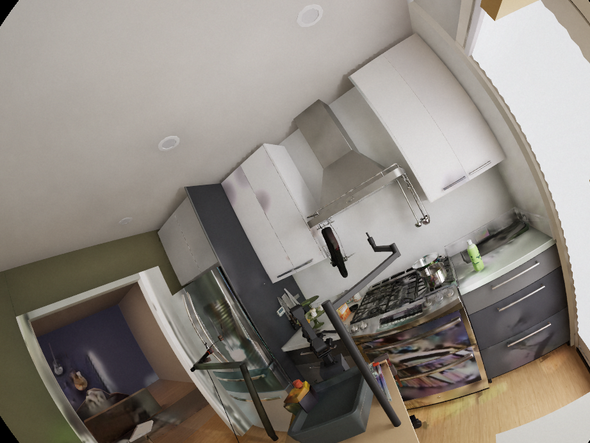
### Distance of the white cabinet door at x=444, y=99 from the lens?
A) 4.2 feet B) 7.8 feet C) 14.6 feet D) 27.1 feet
A)

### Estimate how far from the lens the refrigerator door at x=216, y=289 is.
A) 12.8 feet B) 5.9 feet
B)

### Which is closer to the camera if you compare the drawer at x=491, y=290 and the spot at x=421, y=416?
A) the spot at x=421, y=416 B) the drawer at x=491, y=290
B)

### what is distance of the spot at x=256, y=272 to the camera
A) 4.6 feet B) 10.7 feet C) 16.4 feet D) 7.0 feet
D)

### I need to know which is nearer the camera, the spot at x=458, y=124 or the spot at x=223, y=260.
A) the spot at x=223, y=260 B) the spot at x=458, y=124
B)

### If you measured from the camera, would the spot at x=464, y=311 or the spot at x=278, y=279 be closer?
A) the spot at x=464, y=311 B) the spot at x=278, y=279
A)

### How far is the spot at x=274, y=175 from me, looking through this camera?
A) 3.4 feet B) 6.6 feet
B)

